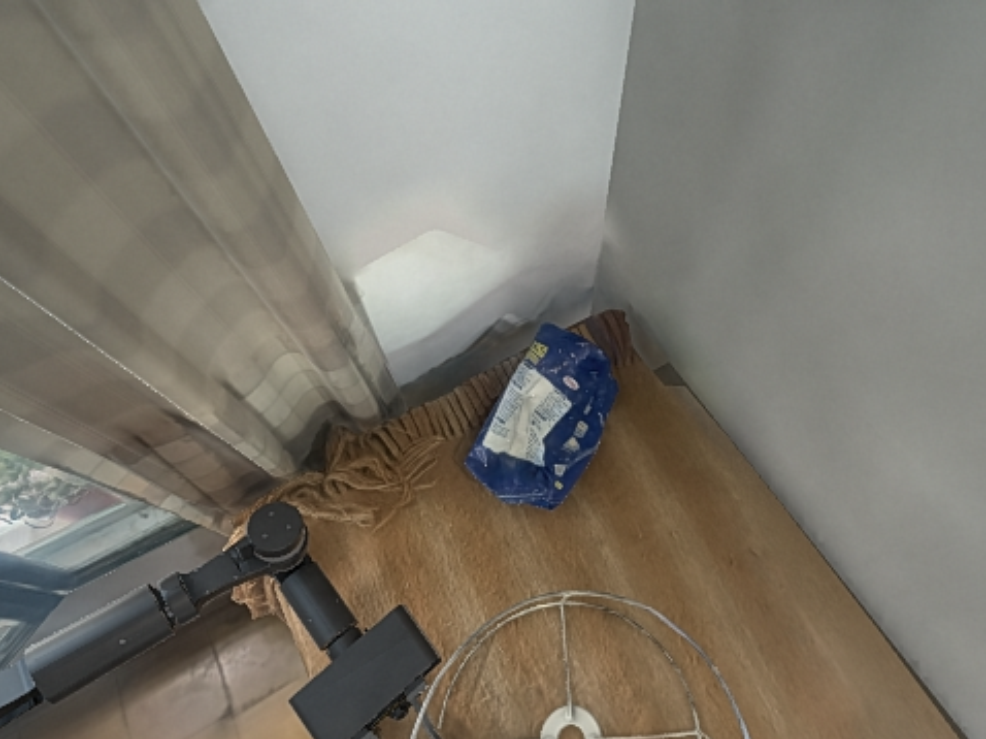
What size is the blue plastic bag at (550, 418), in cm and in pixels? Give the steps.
Physical size ~ 27.4 cm
Endpoints: (503, 501), (593, 344)
Size in pixels = sqrt((593 - 503)**2 + (501 - 344)**2) = 181 px
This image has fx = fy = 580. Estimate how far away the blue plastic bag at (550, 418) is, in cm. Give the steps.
Distance from the camera = focal length * physical size / size in pixels = 580 * 27.4 / 181 = 87.8 cm
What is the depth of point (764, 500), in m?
0.85
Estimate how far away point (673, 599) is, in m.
0.78
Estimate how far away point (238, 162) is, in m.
0.48
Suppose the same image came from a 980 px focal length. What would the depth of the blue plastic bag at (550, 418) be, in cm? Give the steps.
Distance from the camera = focal length * physical size / size in pixels = 980 * 27.4 / 181 = 148.4 cm
